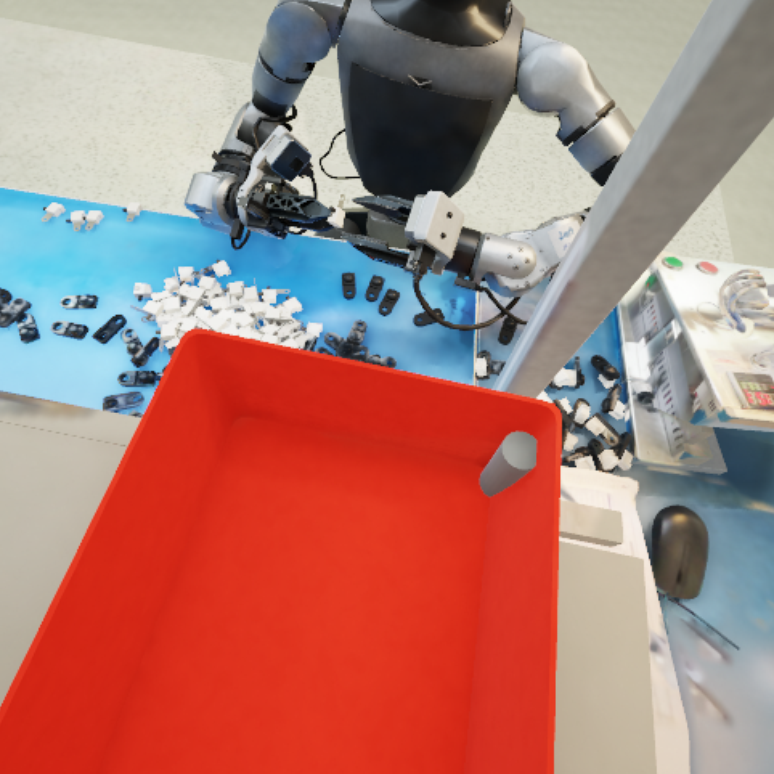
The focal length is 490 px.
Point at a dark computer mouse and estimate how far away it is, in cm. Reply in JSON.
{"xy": [689, 554], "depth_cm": 52.6}
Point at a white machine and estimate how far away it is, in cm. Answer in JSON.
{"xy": [678, 347], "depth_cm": 56.4}
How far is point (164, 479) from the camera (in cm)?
28.5
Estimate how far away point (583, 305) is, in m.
0.336
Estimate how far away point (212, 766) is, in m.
0.268
